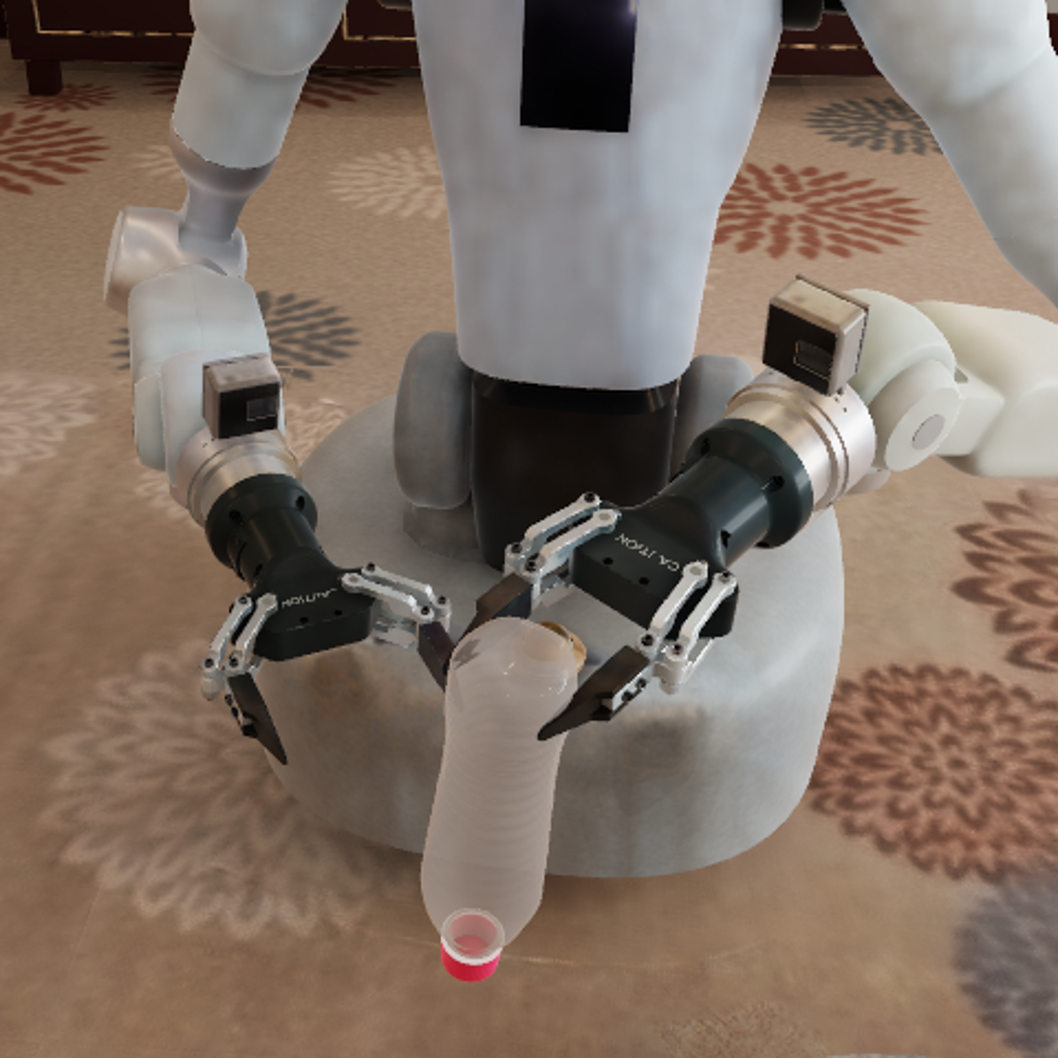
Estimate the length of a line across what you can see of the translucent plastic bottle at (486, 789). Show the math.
True span ≈ 5.3 cm
Edges: (438, 781), (552, 801)
Span in pixels = √((552 − 438)² + (801 − 781)²) = 116 px
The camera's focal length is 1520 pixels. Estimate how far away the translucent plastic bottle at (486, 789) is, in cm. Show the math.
Distance = focal length × true span / span in pixels = 1520 × 5.3 / 116 = 69.4 cm
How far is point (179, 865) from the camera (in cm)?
134.2
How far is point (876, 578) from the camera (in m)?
1.726
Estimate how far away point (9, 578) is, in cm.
172.7
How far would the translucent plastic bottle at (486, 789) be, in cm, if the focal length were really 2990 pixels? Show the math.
Distance = focal length × true span / span in pixels = 2990 × 5.3 / 116 = 136.6 cm
